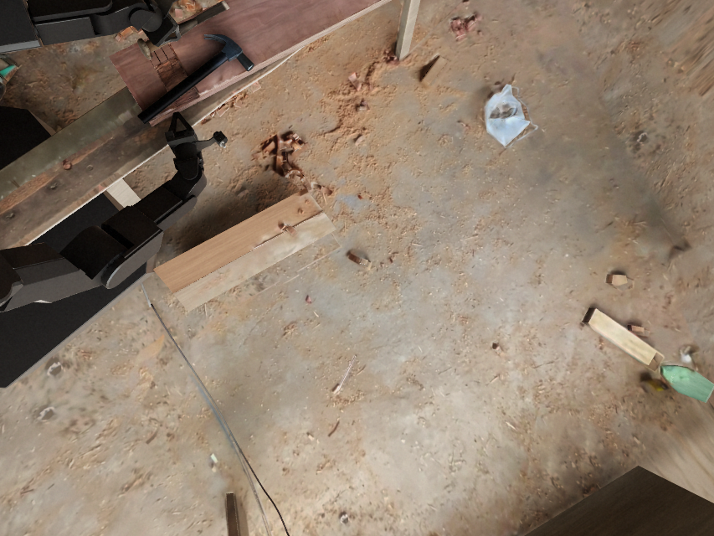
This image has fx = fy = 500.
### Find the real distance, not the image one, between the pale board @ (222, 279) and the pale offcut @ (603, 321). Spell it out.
One hundred fifty-two centimetres

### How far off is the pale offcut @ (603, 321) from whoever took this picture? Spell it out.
Two hundred nine centimetres

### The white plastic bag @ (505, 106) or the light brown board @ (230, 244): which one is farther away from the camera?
The white plastic bag

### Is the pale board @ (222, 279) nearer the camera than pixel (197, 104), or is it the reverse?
Pixel (197, 104)

